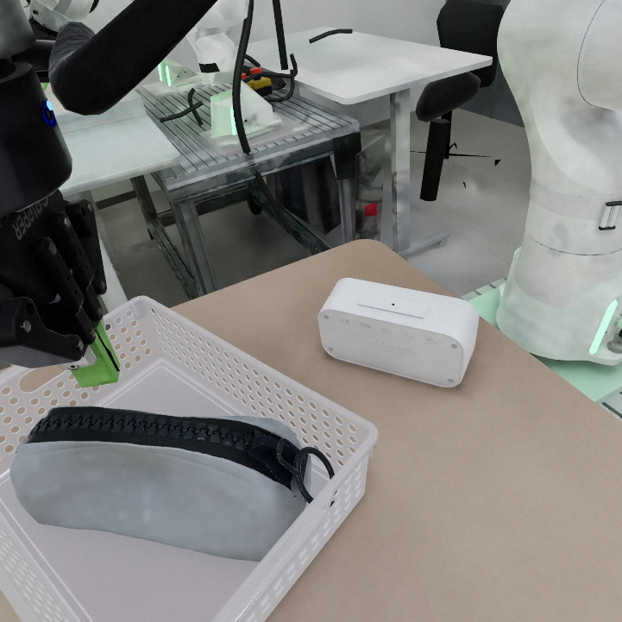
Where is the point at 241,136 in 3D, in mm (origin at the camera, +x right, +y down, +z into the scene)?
(-193, -482, 1357)

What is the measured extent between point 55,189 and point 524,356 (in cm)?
41.2

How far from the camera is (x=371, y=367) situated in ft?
1.542

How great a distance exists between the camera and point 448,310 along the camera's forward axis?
16.51 inches

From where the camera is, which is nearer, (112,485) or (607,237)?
(112,485)

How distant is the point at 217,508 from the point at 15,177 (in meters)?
0.226

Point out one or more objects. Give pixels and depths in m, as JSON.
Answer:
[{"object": "grey pencil case", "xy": [168, 501], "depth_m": 0.343}, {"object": "white rounded box", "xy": [408, 335], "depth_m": 0.418}]

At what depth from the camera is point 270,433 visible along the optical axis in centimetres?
33.0

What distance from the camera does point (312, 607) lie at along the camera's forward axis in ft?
1.026

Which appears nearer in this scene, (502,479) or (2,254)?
(2,254)

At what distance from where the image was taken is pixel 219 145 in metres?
1.425

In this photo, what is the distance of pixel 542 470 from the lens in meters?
0.370

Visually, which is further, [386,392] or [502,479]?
[386,392]

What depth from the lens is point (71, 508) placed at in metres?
0.358

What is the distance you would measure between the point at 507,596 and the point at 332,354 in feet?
0.809

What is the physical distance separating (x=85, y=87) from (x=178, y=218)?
125.7cm

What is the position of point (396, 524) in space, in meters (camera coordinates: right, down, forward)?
(0.061, 0.153, 0.350)

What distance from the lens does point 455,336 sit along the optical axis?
399mm
